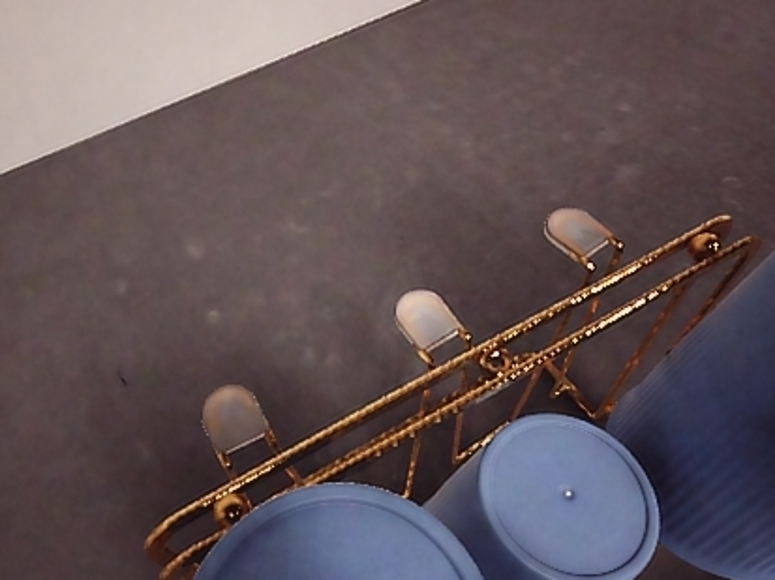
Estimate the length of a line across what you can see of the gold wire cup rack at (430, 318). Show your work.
True size ≈ 20.7 cm
Opposite edges: (144, 543), (726, 238)
Apparent size = sqrt((726 - 144)^2 + (543 - 238)^2) = 657 px
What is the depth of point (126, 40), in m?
0.489
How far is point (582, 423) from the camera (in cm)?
18.4
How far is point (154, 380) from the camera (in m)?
0.375
